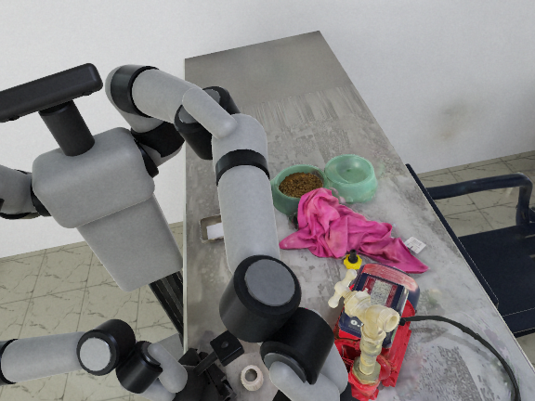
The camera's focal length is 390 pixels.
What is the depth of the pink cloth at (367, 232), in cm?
85.4
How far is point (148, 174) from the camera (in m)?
0.761
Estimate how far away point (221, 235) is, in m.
0.974
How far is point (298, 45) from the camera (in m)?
1.631
